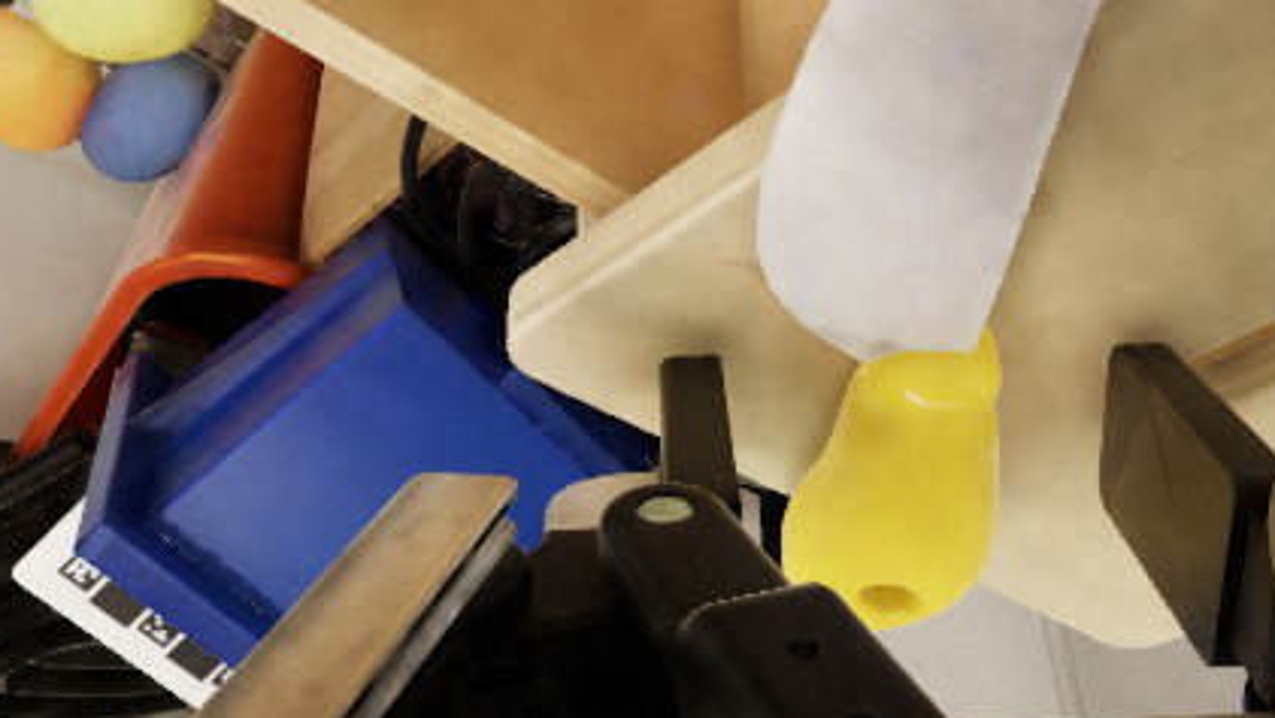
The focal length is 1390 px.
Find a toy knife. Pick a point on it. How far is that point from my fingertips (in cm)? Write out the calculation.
Where the fingertips would meet: at (908, 411), depth ≈ 17.4 cm
Toy knife: at (919, 225), depth ≈ 13.9 cm
Ahead = object depth − fingertip depth = 13.9 − 17.4 = -3.5 cm
Right of the fingertips ≈ -0.5 cm
Down from the fingertips ≈ -2.2 cm
Straight-line distance = √(ahead² + right² + down²) = √((-3.5)² + (-0.5)² + (-2.2)²) = 4.2 cm
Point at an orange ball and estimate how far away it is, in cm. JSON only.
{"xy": [4, 95], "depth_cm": 67.8}
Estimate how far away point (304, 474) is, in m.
0.460
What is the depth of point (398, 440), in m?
0.465
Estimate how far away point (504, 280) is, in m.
0.578
